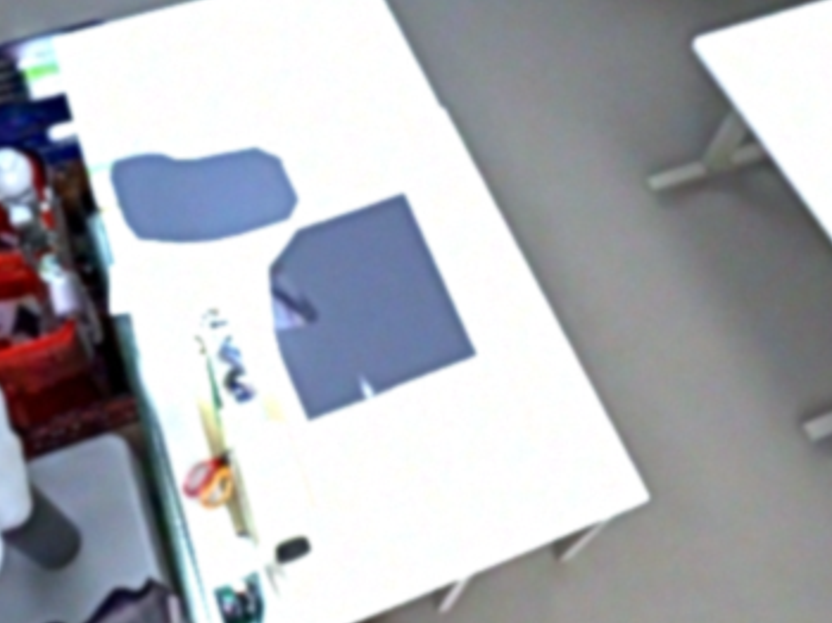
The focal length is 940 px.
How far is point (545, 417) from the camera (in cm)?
212.1
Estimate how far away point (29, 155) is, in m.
2.64
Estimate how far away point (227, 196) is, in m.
2.40
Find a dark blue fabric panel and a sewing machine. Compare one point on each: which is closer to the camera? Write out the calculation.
Dark blue fabric panel: at (181, 196), depth ≈ 239.5 cm
Sewing machine: at (241, 388), depth ≈ 189.9 cm
Depths: 189.9 < 239.5
Closer: sewing machine
